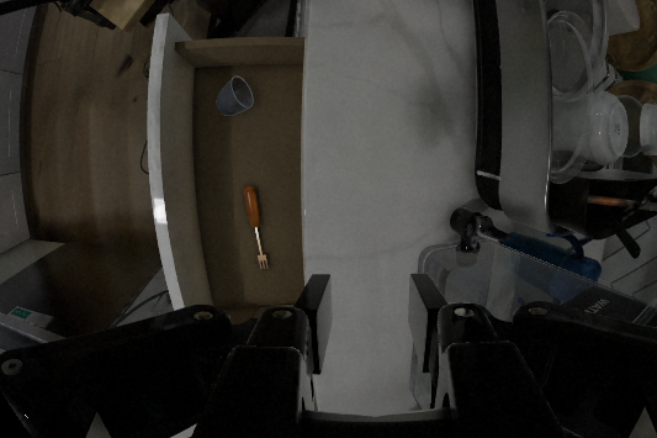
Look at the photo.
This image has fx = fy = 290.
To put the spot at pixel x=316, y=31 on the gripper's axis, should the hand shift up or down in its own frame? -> up
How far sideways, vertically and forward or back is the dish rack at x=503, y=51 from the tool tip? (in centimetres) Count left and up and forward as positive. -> [-14.0, 18.2, 14.5]
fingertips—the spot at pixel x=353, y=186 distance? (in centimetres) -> 20.2
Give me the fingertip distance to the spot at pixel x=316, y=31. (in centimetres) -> 26.2
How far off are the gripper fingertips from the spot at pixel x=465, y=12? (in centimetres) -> 35.6
